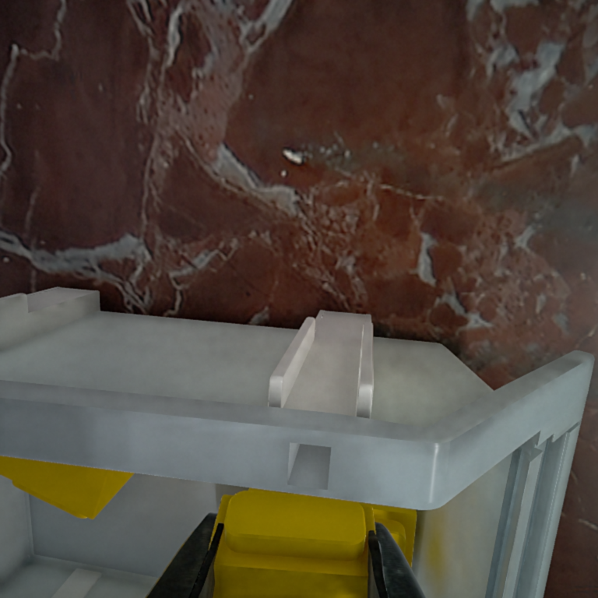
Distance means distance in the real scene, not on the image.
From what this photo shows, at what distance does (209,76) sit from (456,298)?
9.6 centimetres

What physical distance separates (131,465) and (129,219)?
0.10 meters

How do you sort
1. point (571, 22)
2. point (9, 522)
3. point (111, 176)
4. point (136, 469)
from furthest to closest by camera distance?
1. point (9, 522)
2. point (111, 176)
3. point (571, 22)
4. point (136, 469)

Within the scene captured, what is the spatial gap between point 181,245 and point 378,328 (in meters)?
0.07

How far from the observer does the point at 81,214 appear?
0.14 meters

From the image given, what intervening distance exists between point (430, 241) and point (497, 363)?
0.04 m

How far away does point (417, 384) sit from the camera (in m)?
0.10

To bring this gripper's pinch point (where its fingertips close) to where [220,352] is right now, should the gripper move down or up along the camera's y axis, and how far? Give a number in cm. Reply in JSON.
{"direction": "up", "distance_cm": 4.0}

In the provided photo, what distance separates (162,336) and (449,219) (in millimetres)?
87

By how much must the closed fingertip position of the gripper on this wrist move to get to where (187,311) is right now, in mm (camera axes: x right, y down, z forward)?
(-35, -50, 48)

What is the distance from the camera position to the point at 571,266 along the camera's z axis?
123 mm

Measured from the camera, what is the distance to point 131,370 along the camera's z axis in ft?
0.33

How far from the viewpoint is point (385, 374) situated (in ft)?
0.34

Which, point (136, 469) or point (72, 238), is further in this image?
point (72, 238)

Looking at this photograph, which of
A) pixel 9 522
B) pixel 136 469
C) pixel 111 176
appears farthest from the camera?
pixel 9 522

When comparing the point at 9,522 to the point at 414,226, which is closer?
the point at 414,226

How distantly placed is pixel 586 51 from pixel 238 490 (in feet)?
0.54

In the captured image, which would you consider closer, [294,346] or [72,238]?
[294,346]

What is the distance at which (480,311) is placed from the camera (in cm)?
13.0

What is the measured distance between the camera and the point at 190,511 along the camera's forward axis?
0.16 m

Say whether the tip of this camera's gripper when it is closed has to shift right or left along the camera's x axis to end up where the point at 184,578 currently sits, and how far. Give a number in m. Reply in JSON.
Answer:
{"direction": "left", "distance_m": 0.018}

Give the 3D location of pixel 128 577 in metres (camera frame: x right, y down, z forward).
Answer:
(-0.064, 0.104, 0.167)

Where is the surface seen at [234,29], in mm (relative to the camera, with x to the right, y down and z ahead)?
(-18, -76, 125)

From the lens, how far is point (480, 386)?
0.332ft

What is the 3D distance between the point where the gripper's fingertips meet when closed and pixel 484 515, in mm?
44

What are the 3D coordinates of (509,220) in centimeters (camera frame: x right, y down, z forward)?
(5.8, -2.2, 12.4)

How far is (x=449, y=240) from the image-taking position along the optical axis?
0.13 m
